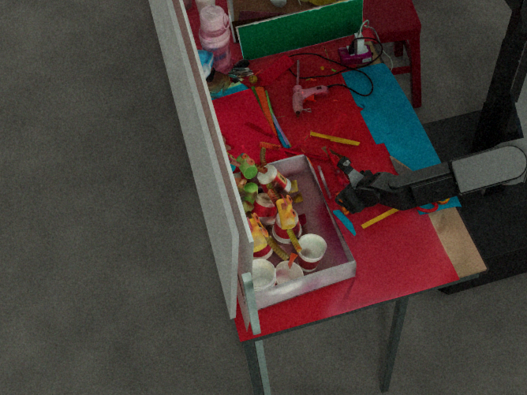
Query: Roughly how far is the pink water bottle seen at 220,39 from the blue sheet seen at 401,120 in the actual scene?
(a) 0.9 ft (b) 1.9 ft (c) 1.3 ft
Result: b
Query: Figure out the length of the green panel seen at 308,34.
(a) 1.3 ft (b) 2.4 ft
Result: a
